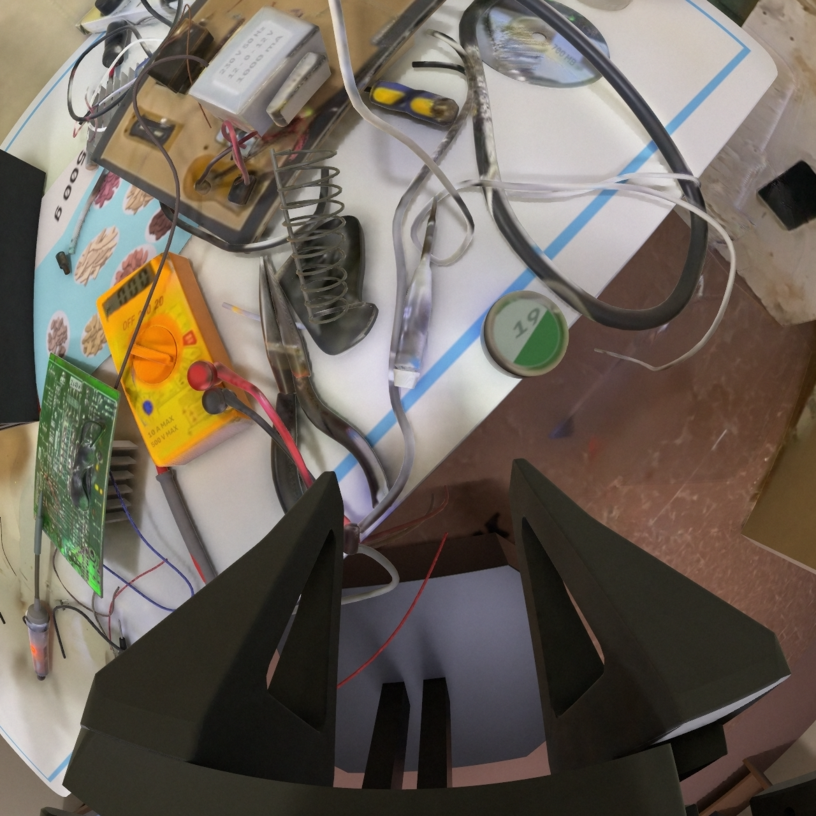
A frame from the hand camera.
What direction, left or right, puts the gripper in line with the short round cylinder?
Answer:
Right.
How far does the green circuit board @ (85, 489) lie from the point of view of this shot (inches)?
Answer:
9.0 inches.
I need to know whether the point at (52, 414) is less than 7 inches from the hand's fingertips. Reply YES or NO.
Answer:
NO.
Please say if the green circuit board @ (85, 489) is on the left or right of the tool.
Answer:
Left.
